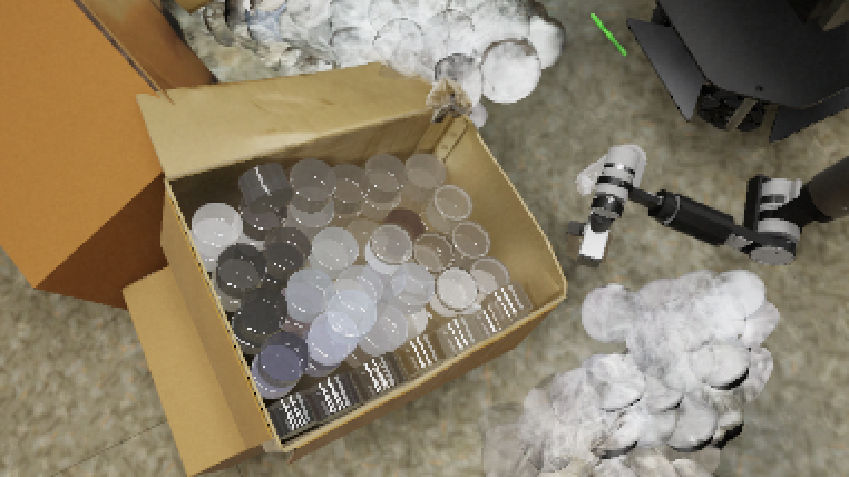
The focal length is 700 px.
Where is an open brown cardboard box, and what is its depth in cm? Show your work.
Pixel: (493, 199)
Edges: (198, 332), (521, 197)
Size in the image = √((521 - 198)² + (332 - 197)²) = 350 px
Actual size ≈ 69.8 cm
Depth = focal length × actual size / size in the image = 700 × 69.8 / 350 = 139.6 cm
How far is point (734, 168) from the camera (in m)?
1.60
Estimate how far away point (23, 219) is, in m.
1.36
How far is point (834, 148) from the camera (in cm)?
157.6
